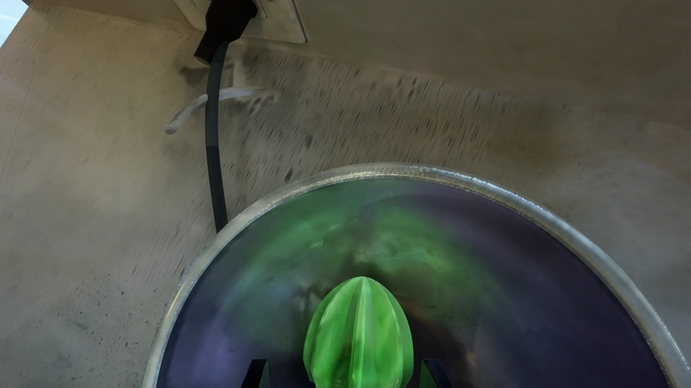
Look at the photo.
1. After going 0.2 m forward, am I still short of the power cord at pixel (233, 21)? True or false?
false
2. depth from camera for the green lemon reamer
~0.154 m
3. Seen from my wrist camera, is the green lemon reamer above or below my line, and how far?
up by 0.021 m
